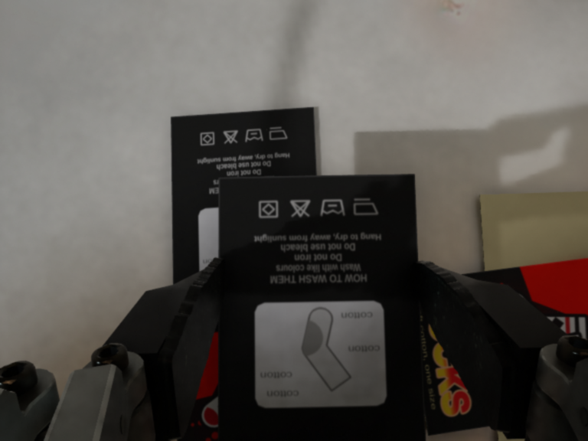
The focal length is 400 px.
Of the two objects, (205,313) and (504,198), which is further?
(504,198)

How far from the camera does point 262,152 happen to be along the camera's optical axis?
0.602 ft

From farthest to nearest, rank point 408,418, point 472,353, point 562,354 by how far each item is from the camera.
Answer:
1. point 408,418
2. point 472,353
3. point 562,354

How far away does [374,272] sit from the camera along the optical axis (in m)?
0.129

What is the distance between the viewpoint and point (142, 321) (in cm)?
8.3

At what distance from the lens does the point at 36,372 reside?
0.063 meters

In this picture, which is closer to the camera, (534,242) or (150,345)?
(150,345)

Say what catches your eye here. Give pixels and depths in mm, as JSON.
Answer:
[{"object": "rectangular card", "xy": [518, 227], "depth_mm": 180}]

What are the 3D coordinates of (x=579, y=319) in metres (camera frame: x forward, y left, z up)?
(0.175, -0.124, -0.043)

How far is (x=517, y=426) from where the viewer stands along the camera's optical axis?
0.076m

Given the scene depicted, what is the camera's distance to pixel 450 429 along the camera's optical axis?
17.0cm

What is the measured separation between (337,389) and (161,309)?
66mm

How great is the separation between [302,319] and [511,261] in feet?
0.354

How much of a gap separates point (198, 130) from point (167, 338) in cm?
12.6

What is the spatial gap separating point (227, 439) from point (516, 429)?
8.4 centimetres

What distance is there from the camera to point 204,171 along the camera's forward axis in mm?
183

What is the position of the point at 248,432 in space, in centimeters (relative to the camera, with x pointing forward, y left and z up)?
(12.4, 1.4, -6.6)

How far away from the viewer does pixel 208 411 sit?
0.570ft
